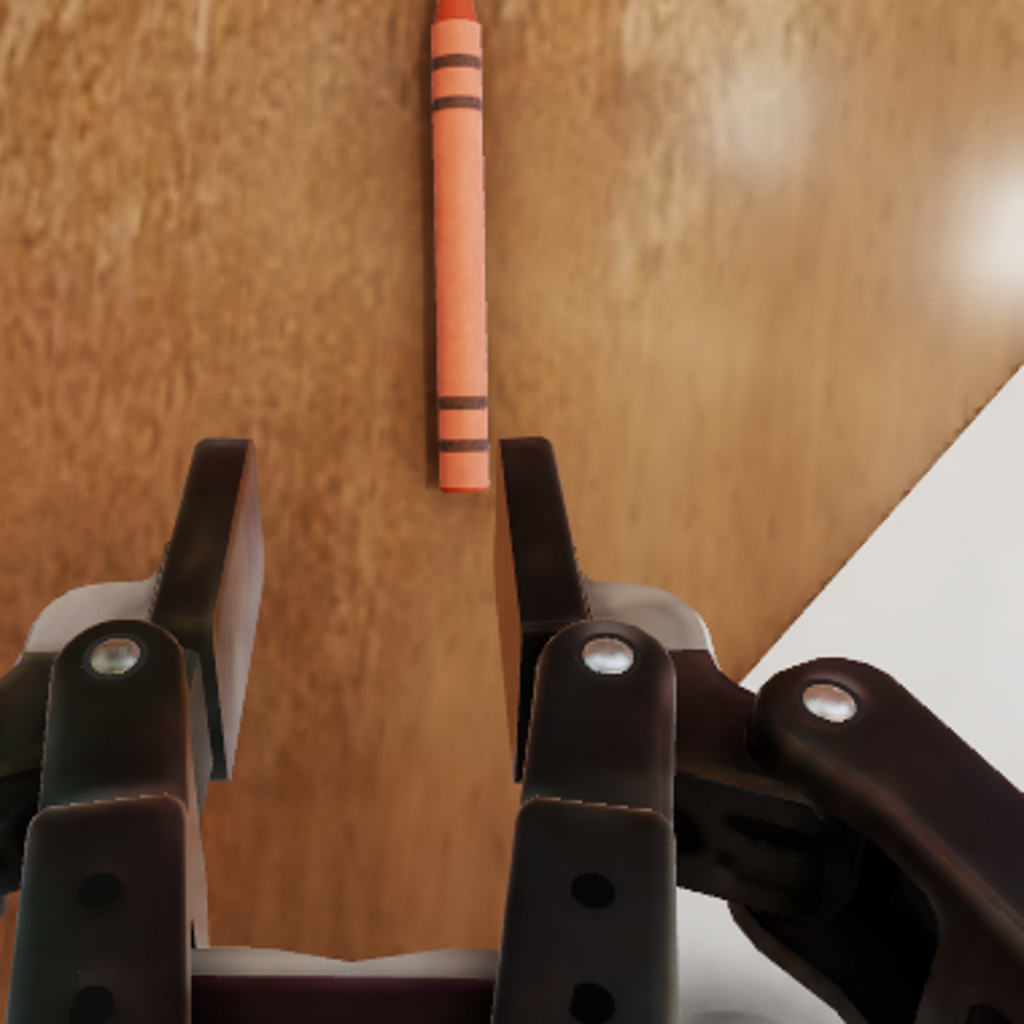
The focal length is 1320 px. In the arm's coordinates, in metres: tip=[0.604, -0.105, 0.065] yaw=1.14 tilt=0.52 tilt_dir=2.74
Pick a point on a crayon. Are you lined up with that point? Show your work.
Crayon: at (462, 111)
Spot straight below the gripper: (388, 477)
Error right in the image ≈ 0.012 m
Error up in the image ≈ 0.058 m
Image right, in the arm's axes = (cos(yaw), sin(yaw)) = (cos(1.14), sin(1.14)) = (0.418, 0.909)
Image up, in the arm's axes = (-sin(yaw), cos(yaw)) = (-0.909, 0.418)
Move = error right × image right + error up × image up = 0.012 × (0.418, 0.909) + 0.058 × (-0.909, 0.418) = (-0.048, 0.035) m
New position = tip + move = (0.604, -0.105) + (-0.048, 0.035) = (0.556, -0.070) m
Distance to move = √((-0.048)² + 0.035²) = 0.059 m
Lined up (within 0.02 m)? 0.059 ≥ 0.02, so no
